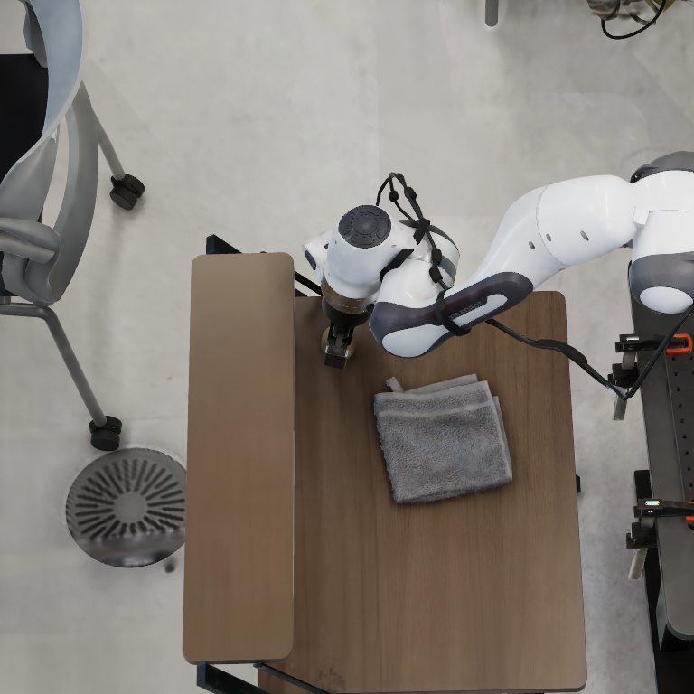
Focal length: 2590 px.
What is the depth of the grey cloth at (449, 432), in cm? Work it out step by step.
True span ~ 18.0 cm
Edge pixels: (382, 445), (503, 422)
Span in the image = sqrt((503 - 382)**2 + (445 - 422)**2) = 123 px
Depth = focal length * true span / span in the image = 2590 * 18.0 / 123 = 379.0 cm
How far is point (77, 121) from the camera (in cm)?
429.9
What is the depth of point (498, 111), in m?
4.859
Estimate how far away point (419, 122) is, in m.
4.853
